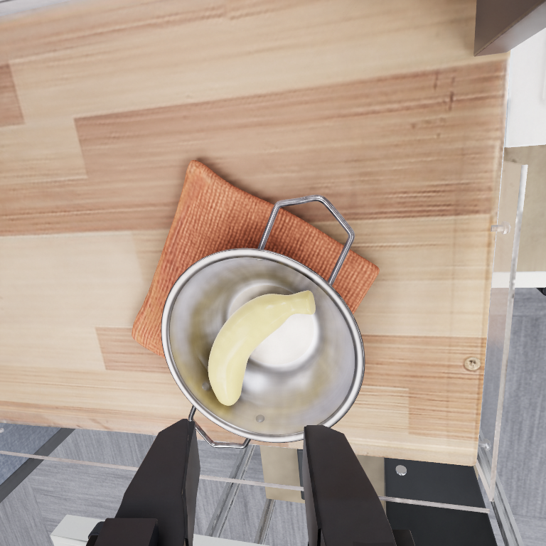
Prompt: Along the viewing direction, how far away is the yellow banana seen at (x=247, y=322)?
Response: It's about 189 millimetres away.

Prompt: What's the distance from my viewpoint to pixel (x=106, y=509)?
Response: 1253 millimetres.

Prompt: What's the camera depth reading for pixel (x=19, y=109)?
Response: That's 212 millimetres.

Prompt: Which one is farther, camera-wise: pixel (x=288, y=385) or pixel (x=397, y=167)?
Response: Pixel (x=288, y=385), I'd say.

Prompt: How far is pixel (x=271, y=154) from where the picture was taken?
Response: I'd estimate 189 millimetres.

Prompt: Please verify whether the lens is less than 80 millimetres from pixel (x=77, y=40). Yes or no?
Response: no

Prompt: distance from camera to pixel (x=254, y=77)?
Response: 179 millimetres or so.

